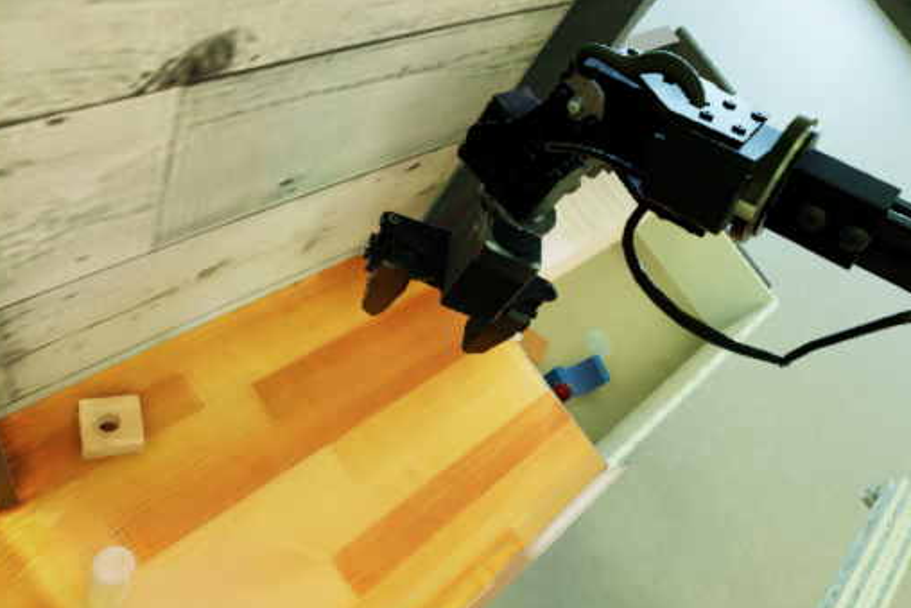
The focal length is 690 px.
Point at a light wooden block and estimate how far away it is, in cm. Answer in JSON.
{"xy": [106, 443], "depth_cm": 37.7}
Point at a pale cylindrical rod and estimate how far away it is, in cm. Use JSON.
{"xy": [108, 589], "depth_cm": 27.4}
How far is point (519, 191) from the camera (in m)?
0.302
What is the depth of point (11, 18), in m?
0.178
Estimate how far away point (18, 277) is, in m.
0.275
